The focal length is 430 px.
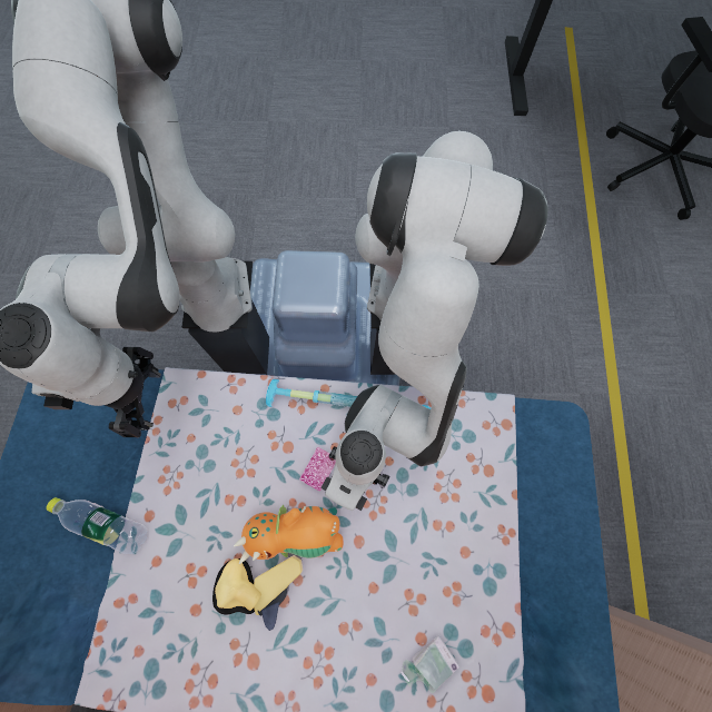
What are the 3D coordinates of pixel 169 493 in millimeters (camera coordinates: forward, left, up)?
(1004, 434, -320)

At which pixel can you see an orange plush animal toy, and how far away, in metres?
[264,536], 0.887 metres

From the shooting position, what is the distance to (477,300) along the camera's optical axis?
2022mm

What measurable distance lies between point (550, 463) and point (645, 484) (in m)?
1.035

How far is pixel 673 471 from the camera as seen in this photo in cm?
176.7

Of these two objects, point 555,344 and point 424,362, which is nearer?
point 424,362

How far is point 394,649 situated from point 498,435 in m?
0.522

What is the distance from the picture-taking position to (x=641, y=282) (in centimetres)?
206.6

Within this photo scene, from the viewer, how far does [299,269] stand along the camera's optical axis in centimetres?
119.9

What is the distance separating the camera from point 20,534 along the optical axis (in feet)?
3.189

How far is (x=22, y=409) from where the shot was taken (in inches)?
42.06

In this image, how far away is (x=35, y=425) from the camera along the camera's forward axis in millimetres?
1056

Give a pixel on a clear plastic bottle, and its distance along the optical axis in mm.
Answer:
(90, 517), 926 mm

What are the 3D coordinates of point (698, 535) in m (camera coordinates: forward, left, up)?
(1.685, -1.335, -0.701)

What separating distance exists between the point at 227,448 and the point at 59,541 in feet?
1.346

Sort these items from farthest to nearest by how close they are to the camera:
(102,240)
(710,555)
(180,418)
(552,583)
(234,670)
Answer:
(710,555) → (180,418) → (552,583) → (234,670) → (102,240)

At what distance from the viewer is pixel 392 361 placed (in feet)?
1.937

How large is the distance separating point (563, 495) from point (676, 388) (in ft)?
4.195

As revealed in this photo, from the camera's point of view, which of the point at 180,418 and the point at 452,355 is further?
the point at 180,418
